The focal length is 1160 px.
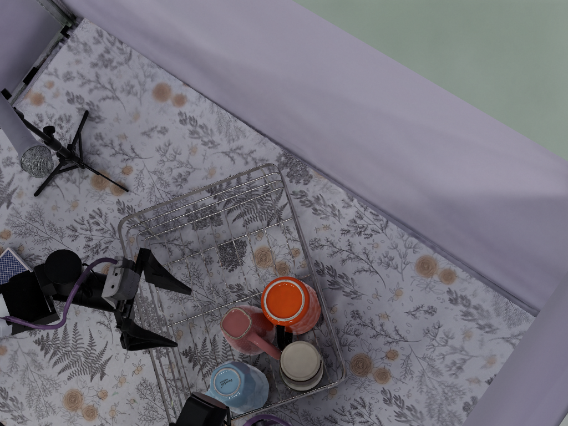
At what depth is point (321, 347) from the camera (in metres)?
2.008

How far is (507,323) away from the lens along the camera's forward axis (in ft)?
6.370

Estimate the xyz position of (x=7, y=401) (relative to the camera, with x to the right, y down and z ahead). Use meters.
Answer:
(-0.504, 0.344, 2.124)

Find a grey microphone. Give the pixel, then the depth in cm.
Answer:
(26, 145), 176.1 cm

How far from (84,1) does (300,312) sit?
68.9cm

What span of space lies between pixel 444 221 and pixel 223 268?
49.8 centimetres

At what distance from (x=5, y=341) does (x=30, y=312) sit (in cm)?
38.3

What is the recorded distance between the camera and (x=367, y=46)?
111.4 centimetres

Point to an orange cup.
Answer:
(288,301)

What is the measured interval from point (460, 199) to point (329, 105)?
0.685ft

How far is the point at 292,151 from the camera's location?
211.1cm

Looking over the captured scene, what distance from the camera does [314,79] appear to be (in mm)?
1413

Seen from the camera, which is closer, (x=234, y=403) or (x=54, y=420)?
(x=234, y=403)

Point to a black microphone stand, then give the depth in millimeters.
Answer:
[50, 140], 2063 millimeters

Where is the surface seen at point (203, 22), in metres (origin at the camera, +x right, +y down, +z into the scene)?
(-0.107, -0.252, 1.539)

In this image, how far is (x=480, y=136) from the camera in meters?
1.146

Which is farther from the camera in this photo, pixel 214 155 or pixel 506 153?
pixel 214 155

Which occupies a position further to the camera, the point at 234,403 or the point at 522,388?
the point at 234,403

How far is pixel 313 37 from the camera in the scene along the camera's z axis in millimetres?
1221

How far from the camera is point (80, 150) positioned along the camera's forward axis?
7.199 feet

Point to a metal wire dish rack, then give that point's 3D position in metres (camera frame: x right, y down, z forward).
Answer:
(288, 400), at (0.007, 0.302, 1.881)

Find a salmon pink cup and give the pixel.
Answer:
[249,335]
